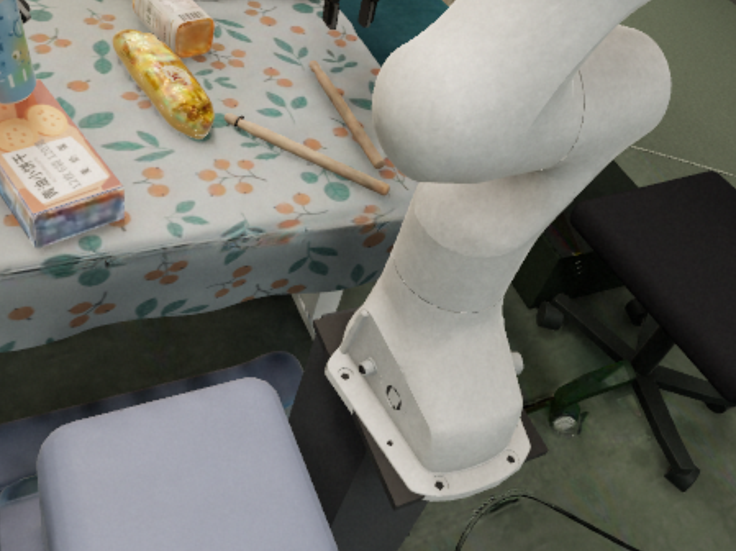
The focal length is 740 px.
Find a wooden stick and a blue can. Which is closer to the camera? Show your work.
Wooden stick: at (235, 120), depth ≈ 95.6 cm
Blue can: at (9, 59), depth ≈ 71.8 cm
Compare the depths: 71.8 < 95.6
Closer to the camera: blue can
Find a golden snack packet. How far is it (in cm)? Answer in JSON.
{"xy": [168, 82], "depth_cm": 93.4}
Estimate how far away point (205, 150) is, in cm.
91.7
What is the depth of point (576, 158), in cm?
55.0
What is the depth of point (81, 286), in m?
0.773
